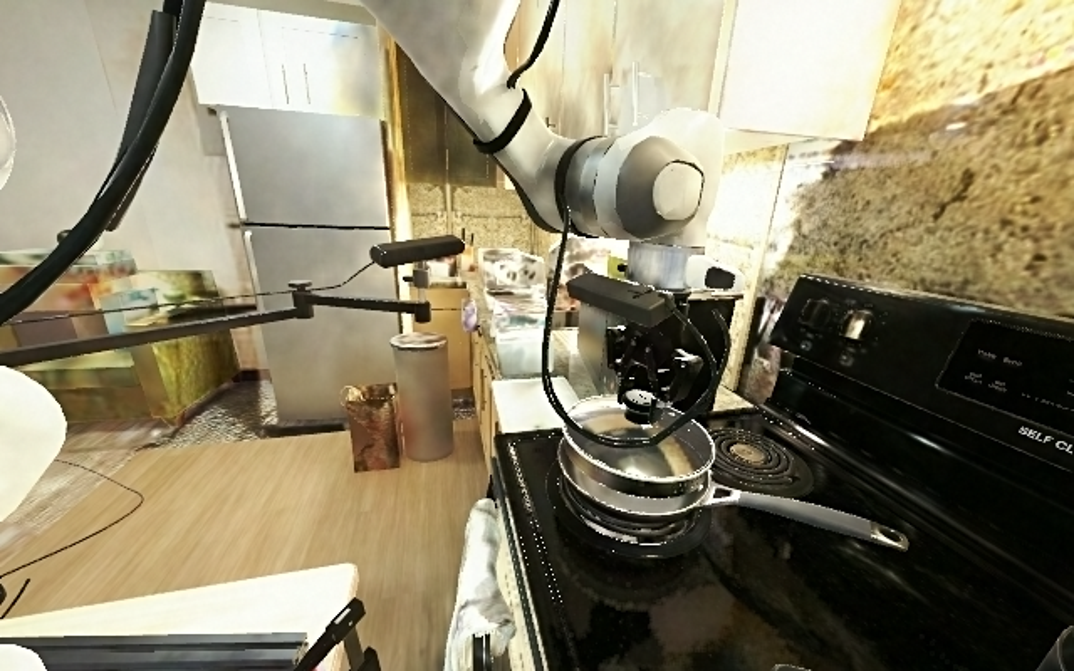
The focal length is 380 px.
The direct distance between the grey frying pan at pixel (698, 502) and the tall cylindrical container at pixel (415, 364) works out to 155.9 cm.
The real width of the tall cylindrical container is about 25.3 cm.
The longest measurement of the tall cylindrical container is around 69.9 cm.
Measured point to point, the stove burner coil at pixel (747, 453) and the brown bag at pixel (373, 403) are 166.6 cm apart.
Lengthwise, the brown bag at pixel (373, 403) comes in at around 43.8 cm.
